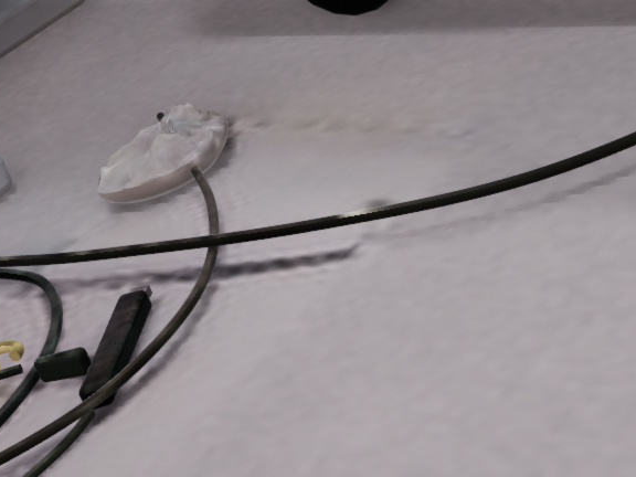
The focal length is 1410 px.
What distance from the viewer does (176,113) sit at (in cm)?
87.1

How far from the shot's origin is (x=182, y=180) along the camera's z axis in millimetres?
818

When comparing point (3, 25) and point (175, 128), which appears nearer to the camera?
point (175, 128)

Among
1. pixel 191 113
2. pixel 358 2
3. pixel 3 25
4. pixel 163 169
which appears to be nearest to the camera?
pixel 163 169

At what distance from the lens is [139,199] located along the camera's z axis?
820mm

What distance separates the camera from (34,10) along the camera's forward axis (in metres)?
1.19

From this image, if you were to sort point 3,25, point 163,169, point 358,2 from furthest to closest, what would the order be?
1. point 3,25
2. point 358,2
3. point 163,169

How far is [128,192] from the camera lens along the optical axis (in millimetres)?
810

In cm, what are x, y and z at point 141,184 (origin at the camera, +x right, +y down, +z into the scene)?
(-10.1, -3.1, 80.7)

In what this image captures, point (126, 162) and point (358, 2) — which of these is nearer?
point (126, 162)

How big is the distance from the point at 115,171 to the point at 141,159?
1.8 cm

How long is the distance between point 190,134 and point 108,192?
0.195 ft

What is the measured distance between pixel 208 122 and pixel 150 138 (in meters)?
0.04

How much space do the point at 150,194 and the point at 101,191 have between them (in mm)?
28

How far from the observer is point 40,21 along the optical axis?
47.03 inches

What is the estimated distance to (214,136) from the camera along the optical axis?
82.4 cm

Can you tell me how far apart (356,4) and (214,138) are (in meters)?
0.20

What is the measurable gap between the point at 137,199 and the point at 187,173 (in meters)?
0.03

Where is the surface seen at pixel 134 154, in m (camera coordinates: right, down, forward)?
(-0.109, -0.050, 0.836)

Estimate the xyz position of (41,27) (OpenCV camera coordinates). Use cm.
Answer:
(-23.4, -17.9, 119.6)

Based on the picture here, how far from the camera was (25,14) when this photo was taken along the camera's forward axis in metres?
1.18

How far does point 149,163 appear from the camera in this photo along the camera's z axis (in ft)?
2.67
